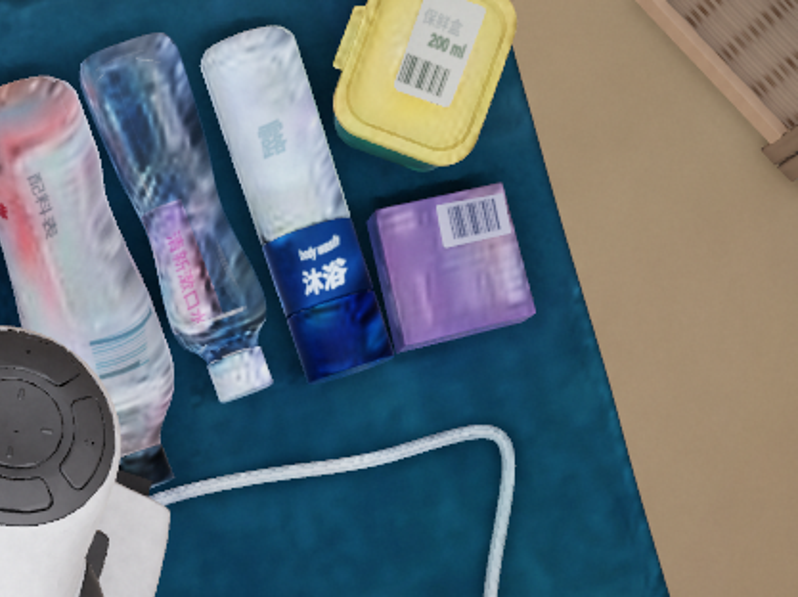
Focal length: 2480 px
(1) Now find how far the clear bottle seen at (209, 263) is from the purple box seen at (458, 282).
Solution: 0.13 m
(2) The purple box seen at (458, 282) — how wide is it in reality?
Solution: 0.07 m
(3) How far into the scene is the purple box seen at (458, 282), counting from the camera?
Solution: 1.25 m
